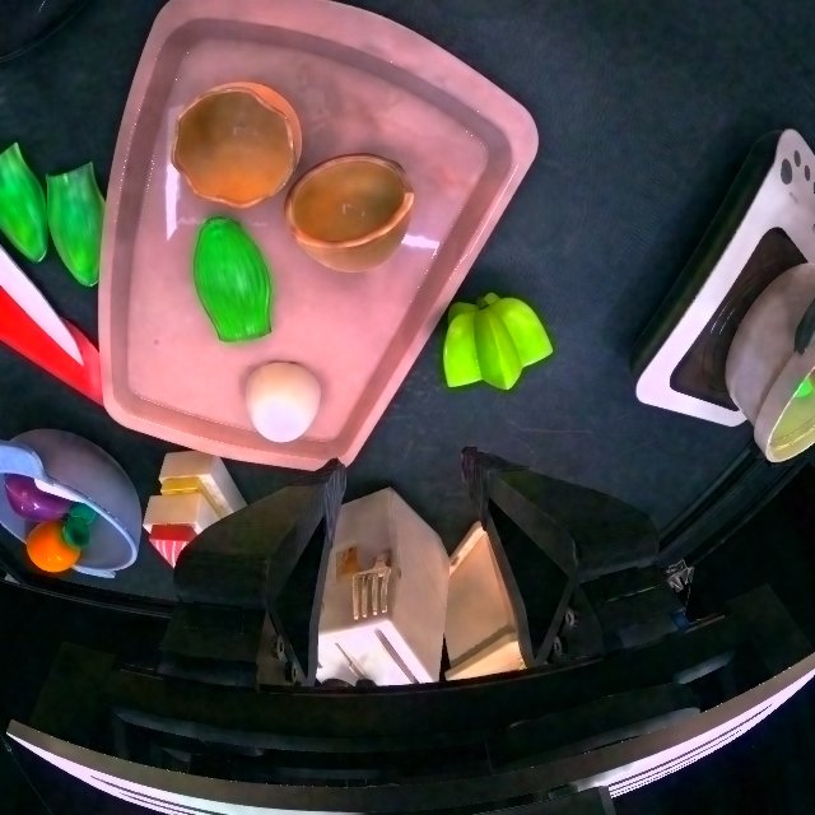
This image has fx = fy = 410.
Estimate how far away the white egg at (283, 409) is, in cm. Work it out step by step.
Physical size ≈ 3.8 cm
Edge pixels: (283, 363), (283, 441)
Size in the image = 441 - 363 = 78 px
Distance from the camera = focal length · physical size / size in the image = 410 · 3.8 / 78 = 20.0 cm
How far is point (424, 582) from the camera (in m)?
0.257
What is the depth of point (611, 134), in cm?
13.6
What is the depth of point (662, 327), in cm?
18.3
